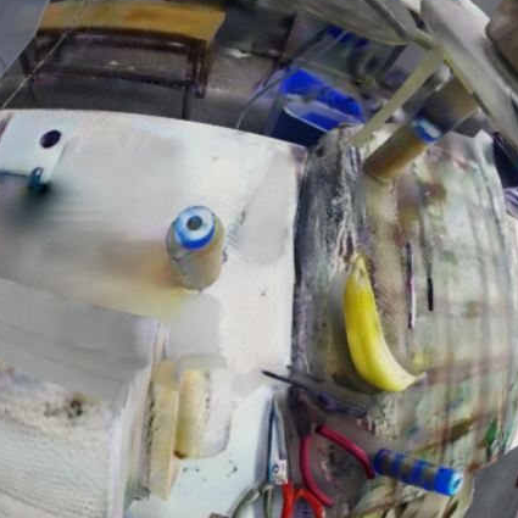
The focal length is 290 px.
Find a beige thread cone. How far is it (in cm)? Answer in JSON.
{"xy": [201, 240], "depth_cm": 20.6}
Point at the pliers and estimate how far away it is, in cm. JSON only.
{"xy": [305, 406], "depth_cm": 27.0}
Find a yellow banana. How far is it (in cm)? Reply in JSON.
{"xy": [380, 360], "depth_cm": 27.4}
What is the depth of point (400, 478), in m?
0.228
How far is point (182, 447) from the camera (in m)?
0.170
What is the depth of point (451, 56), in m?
0.087
